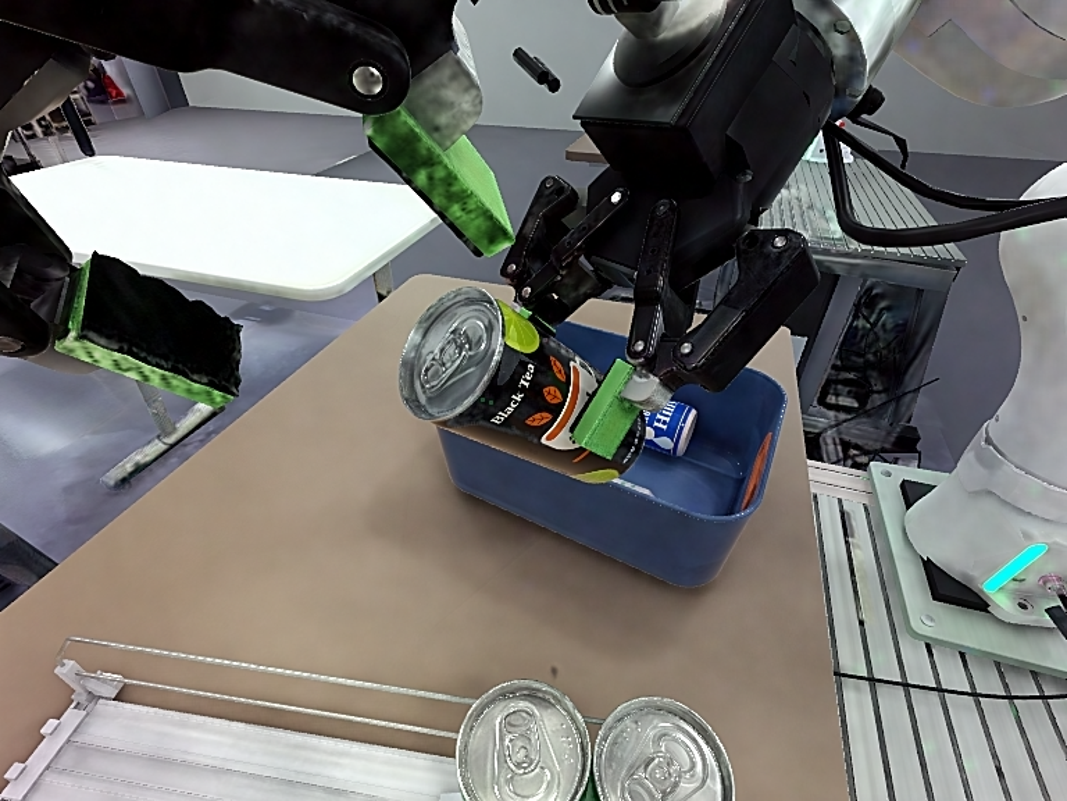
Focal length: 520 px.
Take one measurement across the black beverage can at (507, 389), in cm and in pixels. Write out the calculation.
Actual size ≈ 12.0 cm
Endpoints: (412, 329), (630, 468)
Size in pixels = √((630 - 412)² + (468 - 329)²) = 259 px
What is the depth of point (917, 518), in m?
0.594
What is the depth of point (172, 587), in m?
0.419
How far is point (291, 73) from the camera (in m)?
0.071
